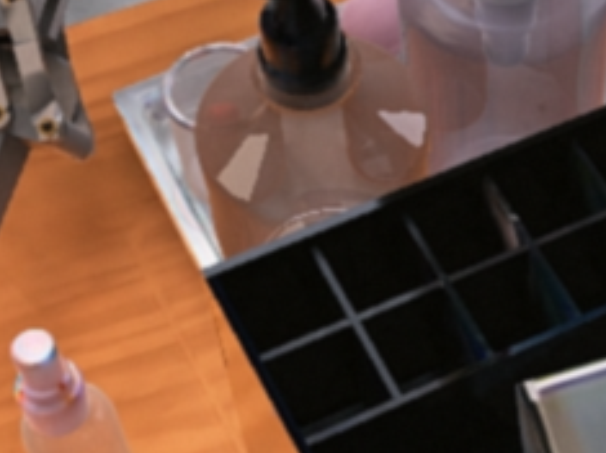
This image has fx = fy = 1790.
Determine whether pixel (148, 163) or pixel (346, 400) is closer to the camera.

Pixel (346, 400).

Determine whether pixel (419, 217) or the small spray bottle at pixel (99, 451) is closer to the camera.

Pixel (419, 217).

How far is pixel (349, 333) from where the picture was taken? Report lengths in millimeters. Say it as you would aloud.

Four hundred eighty-three millimetres.

